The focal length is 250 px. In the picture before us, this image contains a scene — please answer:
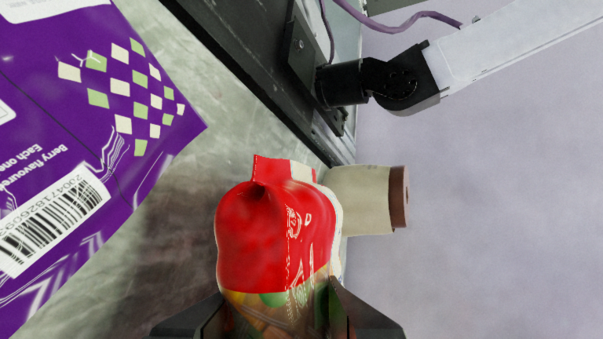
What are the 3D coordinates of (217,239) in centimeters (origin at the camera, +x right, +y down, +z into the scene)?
(-4.6, 3.9, 14.1)

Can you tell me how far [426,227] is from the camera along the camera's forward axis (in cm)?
50.5

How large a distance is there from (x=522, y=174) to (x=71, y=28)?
62.1 centimetres

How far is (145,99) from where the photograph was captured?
123mm

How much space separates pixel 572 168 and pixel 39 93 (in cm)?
66.2

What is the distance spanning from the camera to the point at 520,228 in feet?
1.452

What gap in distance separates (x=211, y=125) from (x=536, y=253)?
1.773 ft

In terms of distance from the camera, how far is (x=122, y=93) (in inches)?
4.48

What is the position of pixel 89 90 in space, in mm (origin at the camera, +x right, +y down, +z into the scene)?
(-85, -32, 102)

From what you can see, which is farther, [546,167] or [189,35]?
[546,167]

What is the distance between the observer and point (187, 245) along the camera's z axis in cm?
19.0

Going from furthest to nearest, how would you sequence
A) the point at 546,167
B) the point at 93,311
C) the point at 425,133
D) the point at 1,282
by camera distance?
the point at 425,133 → the point at 546,167 → the point at 93,311 → the point at 1,282

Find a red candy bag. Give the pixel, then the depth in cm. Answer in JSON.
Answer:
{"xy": [285, 216], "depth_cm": 13.5}

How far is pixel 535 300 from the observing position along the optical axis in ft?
1.328

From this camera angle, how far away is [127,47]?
122 millimetres

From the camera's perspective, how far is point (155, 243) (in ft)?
0.553

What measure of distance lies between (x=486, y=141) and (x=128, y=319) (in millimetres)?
612

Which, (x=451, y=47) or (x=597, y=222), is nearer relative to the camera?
(x=451, y=47)
